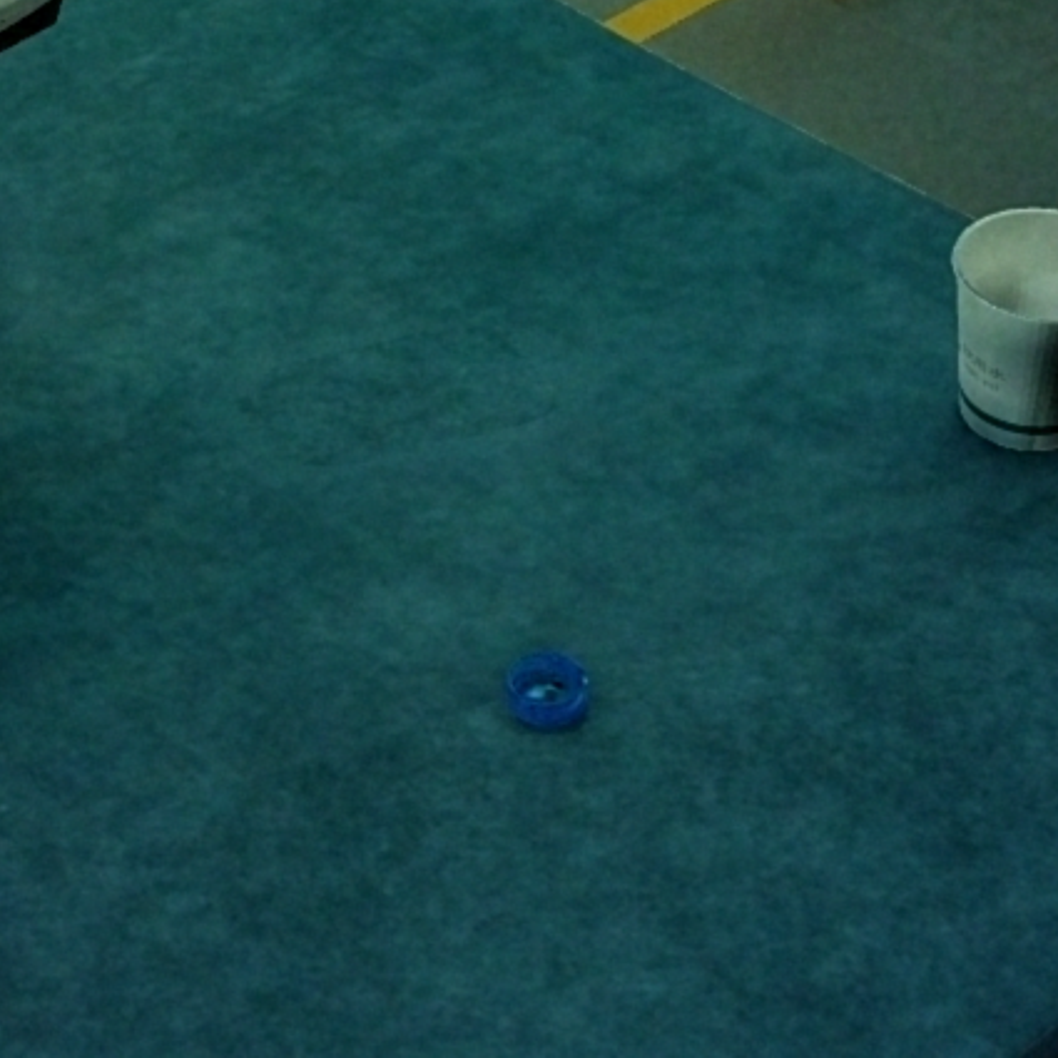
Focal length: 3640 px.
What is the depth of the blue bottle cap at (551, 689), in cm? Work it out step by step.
Real span ≈ 3.0 cm
Edge pixels: (508, 689), (587, 689)
Span in pixels = 587 − 508 = 79 px
Distance = focal length × real span / span in pixels = 3640 × 3.0 / 79 = 138.2 cm
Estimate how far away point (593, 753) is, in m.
1.355
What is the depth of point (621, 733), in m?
1.363
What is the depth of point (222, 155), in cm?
165.9
